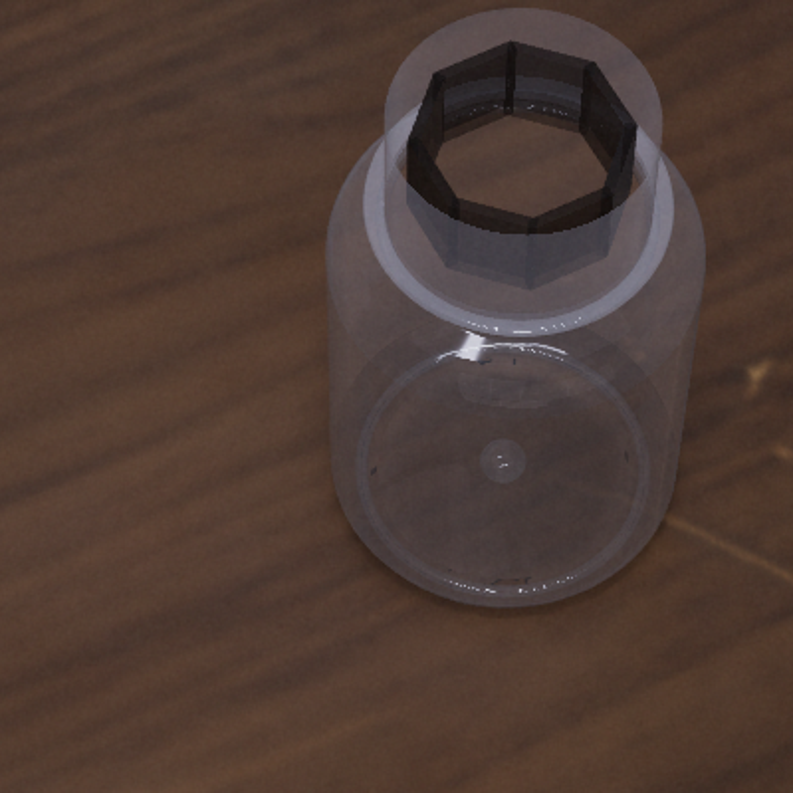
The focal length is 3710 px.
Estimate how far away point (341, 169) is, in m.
0.516
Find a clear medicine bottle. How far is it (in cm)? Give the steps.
Position in the image: (508, 137)
Endpoints: (327, 308), (699, 308)
Size in pixels = 699 - 327 = 372 px
Actual size: about 4.4 cm
Depth = focal length * actual size / size in pixels = 3710 * 4.4 / 372 = 43.9 cm
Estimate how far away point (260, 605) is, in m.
0.480
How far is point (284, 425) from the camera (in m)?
0.494
